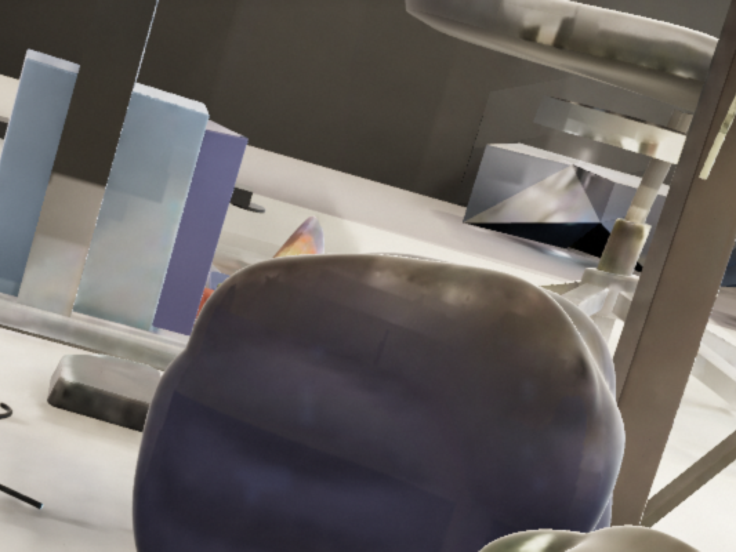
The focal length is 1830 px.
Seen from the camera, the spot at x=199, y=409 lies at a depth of 1.25 m.
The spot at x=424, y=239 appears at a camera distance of 3.61 m.
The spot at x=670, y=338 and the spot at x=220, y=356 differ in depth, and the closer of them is the spot at x=220, y=356.
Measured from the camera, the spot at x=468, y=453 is 1.19 m away.
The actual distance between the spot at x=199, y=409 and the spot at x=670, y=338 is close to 0.44 m.
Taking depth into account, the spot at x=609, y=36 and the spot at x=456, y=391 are 1.15 m apart.
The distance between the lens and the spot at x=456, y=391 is 1.19 m.
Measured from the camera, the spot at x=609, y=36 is 2.25 m away.
